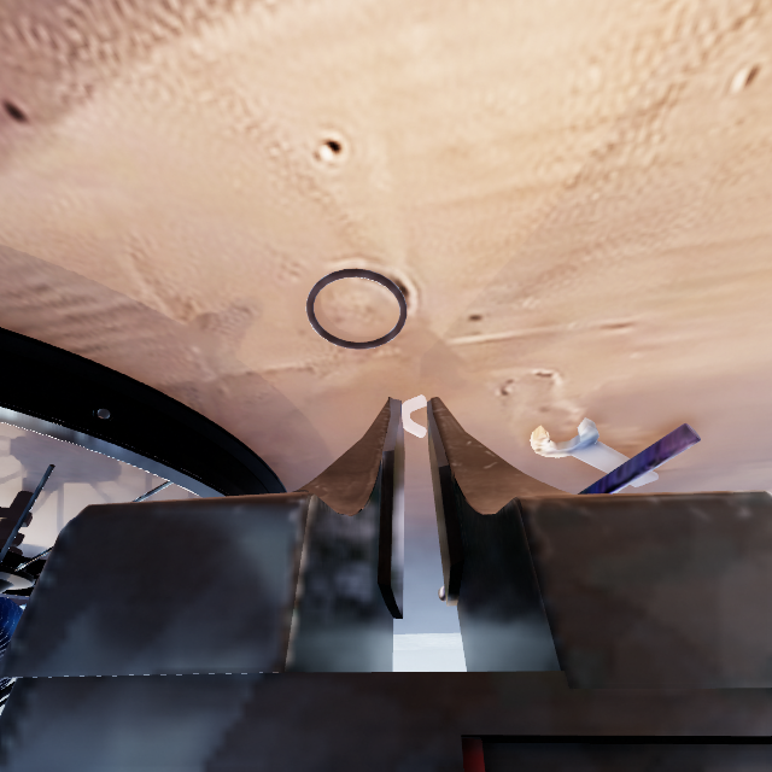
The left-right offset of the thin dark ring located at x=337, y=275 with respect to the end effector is 23 millimeters to the left.
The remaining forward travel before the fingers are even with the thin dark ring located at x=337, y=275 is 13 millimeters.
